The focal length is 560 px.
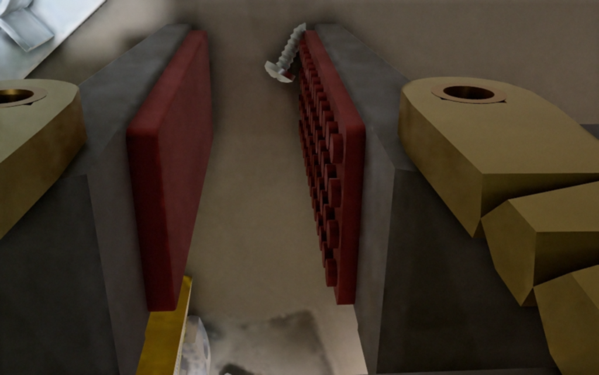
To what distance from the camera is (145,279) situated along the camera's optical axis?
6.0cm

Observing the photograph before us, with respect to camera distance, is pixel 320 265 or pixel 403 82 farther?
pixel 320 265

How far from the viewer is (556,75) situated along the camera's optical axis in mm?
113

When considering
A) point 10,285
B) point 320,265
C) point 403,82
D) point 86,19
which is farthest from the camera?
point 320,265

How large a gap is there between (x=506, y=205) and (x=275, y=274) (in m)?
0.106

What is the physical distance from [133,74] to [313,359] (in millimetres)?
97

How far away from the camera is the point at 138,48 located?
0.269 ft

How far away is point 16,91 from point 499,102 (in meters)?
0.038

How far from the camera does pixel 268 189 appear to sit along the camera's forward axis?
121 millimetres

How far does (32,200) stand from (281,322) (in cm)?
10.7

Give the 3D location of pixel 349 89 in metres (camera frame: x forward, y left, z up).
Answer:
(0.065, -0.006, 0.011)

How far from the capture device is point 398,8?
0.347 feet

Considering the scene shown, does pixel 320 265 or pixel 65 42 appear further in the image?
pixel 320 265

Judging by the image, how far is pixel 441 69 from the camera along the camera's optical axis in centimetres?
11.1

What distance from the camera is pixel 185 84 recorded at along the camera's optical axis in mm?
73

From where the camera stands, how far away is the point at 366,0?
4.12 inches

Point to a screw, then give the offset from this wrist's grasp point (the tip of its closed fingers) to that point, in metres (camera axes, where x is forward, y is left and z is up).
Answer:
(281, 65), offset (-0.001, -0.005, 0.004)

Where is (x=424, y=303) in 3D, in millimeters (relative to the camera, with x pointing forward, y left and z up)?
(47, -11, -10)
